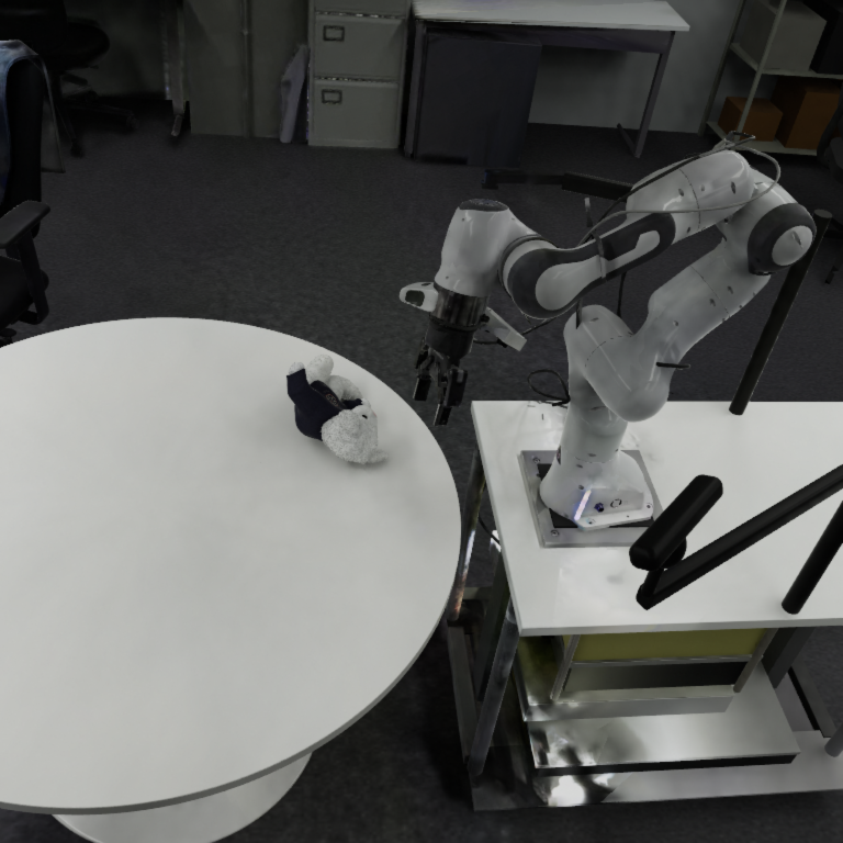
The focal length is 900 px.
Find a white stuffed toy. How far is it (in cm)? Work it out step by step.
Pixel: (334, 426)
Opposite edges: (290, 365), (374, 462)
Size in pixels = √((374 − 290)² + (462 − 365)²) = 128 px
Actual size ≈ 25.6 cm
Depth = focal length × actual size ÷ size in pixels = 900 × 25.6 ÷ 128 = 180.0 cm
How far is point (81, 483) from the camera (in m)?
1.727
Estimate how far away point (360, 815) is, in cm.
203.7
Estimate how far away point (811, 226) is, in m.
1.350
